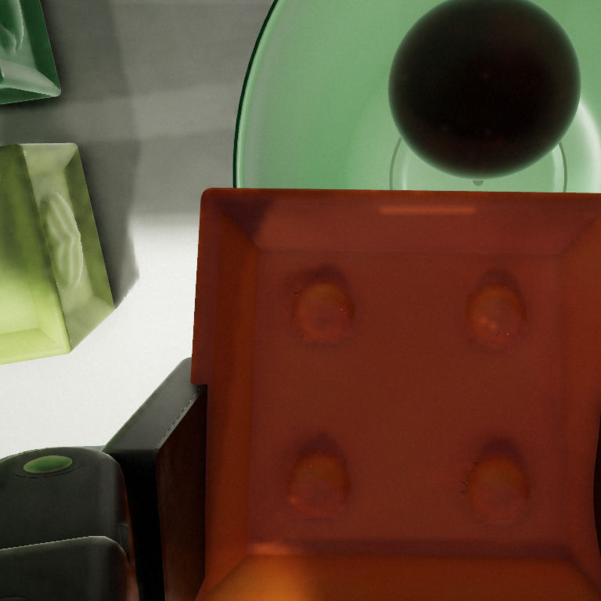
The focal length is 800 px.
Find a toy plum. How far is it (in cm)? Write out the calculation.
Location: (471, 84)
Edge pixels: (388, 89), (581, 89)
Size in the image = 581 - 388 = 193 px
Physical size ≈ 5.2 cm
Distance = focal length * physical size / size in the image = 800 * 5.2 / 193 = 21.6 cm
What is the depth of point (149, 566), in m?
0.080
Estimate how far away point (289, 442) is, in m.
0.101
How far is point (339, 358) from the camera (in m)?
0.103
